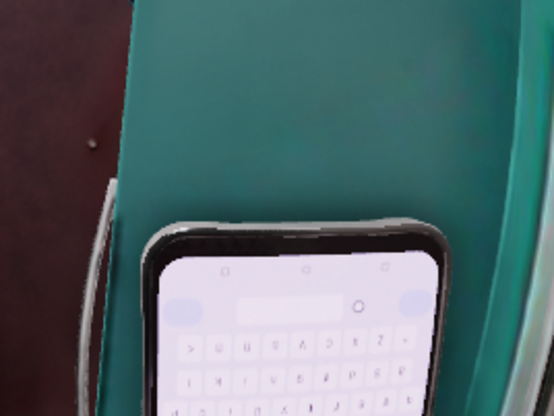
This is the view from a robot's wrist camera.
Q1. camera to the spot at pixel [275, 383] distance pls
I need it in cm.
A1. about 15.6 cm

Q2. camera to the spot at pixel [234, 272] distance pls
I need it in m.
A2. about 0.150 m

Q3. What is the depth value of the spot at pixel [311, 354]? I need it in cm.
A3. about 15.7 cm

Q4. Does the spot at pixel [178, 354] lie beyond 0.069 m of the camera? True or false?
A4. true

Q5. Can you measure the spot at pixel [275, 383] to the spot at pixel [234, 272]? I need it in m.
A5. about 0.031 m

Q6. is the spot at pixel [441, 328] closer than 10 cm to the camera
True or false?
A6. false

